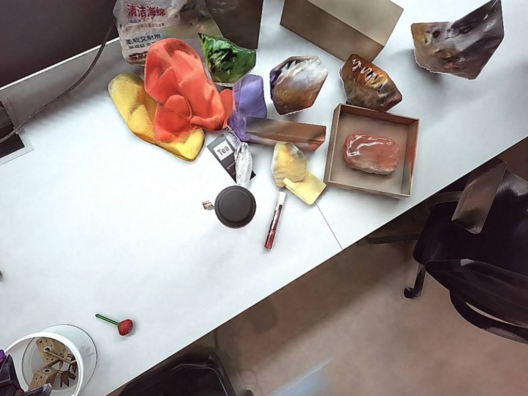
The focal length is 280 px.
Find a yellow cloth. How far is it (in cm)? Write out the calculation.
Position in the image: (138, 115)
Edge pixels: (109, 83), (197, 156)
Span in the image = sqrt((197 - 109)^2 + (156 - 83)^2) = 114 px
Actual span ≈ 26.1 cm
Depth = focal length * actual span / span in the image = 280 * 26.1 / 114 = 64.1 cm
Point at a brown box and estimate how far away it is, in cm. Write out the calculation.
Position in the image: (253, 125)
Edge pixels: (245, 129), (325, 139)
Span in the image = sqrt((325 - 245)^2 + (139 - 129)^2) = 81 px
Actual span ≈ 17.5 cm
Depth = focal length * actual span / span in the image = 280 * 17.5 / 81 = 60.5 cm
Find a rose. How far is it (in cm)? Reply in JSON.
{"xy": [124, 328], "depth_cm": 57.4}
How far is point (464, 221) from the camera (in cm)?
78.8
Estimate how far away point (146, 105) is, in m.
0.636
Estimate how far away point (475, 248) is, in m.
0.984
